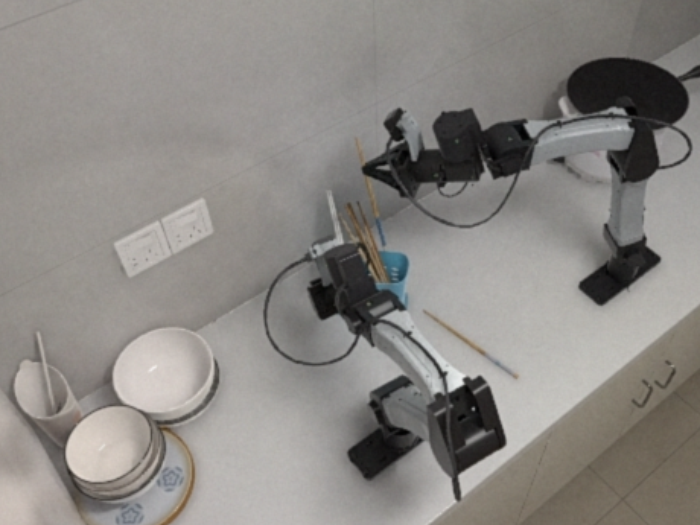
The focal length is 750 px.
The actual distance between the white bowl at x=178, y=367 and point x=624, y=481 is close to 1.38 m.
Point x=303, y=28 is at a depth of 1.24 m.
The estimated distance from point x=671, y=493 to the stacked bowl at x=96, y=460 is 1.62 m.
